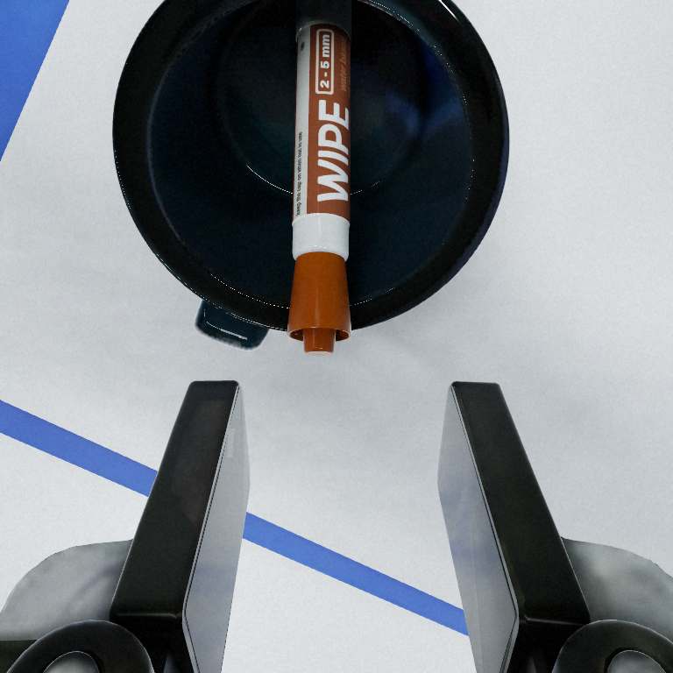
Query: What lateral offset do the fingertips have to make up to be aligned with point (186, 258), in inches? Tell me briefly.
Result: Roughly 1.8 in left.
Query: Tell me the sideways distance I'd have to cover to line up with point (3, 379). In inches, please. Answer in a sentence.
Result: It comes to 6.9 in left.
Query: Is point (665, 135) found on the right side of the jaws from the camera's view?
Result: Yes
Query: How far should I advance the hand so its fingertips are level with point (186, 258), in inches? Tell me briefly.
Result: Approximately 3.5 in.
Query: If the hand keeps moving straight where it points, how far until the fingertips are level with point (665, 135), in inches? Answer in a sentence.
Result: I'd say 7.1 in.
